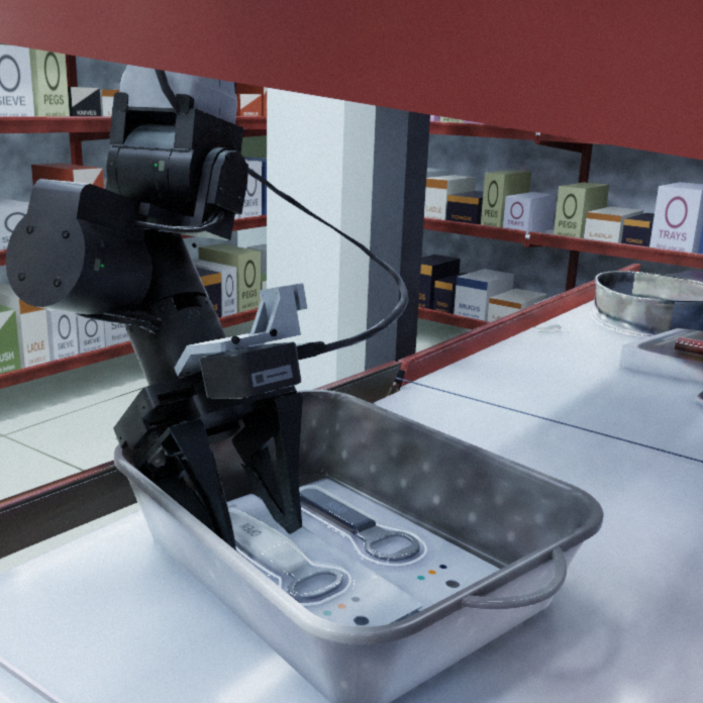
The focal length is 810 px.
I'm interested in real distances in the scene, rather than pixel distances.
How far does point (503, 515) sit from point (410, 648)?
0.16 metres

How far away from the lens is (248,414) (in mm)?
518

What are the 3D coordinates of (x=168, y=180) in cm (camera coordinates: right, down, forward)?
(-11.3, -10.6, 49.8)

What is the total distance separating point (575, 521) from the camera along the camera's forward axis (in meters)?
0.46

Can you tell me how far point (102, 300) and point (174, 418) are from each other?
0.09 metres

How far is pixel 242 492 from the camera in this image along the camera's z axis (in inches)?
22.39

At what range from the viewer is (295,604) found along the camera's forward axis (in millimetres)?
352

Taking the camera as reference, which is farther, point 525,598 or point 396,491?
point 396,491

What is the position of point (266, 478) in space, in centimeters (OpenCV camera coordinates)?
(-5.5, 8.1, 51.7)

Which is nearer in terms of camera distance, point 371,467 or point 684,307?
point 371,467

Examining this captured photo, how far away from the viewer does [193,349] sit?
442mm

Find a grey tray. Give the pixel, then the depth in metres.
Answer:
[395, 453], 0.560 metres

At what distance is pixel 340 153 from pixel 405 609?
6.739ft

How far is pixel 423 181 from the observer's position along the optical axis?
2.888 feet

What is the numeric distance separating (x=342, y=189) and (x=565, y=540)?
206.2 centimetres

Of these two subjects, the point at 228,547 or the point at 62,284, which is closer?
the point at 228,547

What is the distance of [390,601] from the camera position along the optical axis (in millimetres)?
439

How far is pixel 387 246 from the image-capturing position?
883 mm
